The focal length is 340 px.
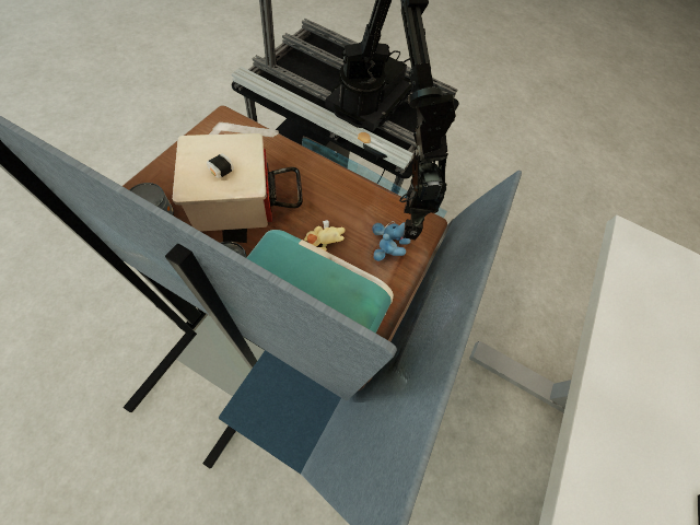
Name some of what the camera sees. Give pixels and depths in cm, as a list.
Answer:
- blue plush elephant toy (389,232): 66.3 cm
- yellow plush toy (315,235): 63.8 cm
- wooden drawer box (223,211): 60.3 cm
- sushi (218,168): 56.2 cm

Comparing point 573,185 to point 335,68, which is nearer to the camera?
point 335,68

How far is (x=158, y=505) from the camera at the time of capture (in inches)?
38.22

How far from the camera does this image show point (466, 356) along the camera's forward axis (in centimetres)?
127.3

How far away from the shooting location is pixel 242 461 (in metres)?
1.043

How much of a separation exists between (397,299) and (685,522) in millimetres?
485

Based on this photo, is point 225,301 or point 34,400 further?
point 34,400

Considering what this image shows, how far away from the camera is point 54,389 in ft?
3.515

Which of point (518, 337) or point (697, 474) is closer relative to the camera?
point (697, 474)

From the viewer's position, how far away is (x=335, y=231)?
648 millimetres

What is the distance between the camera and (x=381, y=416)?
1.721ft

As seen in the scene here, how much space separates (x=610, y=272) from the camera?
2.071ft

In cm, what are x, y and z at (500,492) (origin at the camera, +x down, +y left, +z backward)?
(72.3, -47.2, -108.2)

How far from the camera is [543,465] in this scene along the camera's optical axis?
3.716ft

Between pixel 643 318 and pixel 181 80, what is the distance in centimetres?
207.9

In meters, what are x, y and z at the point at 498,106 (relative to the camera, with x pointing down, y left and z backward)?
(-0.889, -0.845, -1.965)

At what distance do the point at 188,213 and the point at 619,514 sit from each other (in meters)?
0.770

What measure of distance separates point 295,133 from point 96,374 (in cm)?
99.3
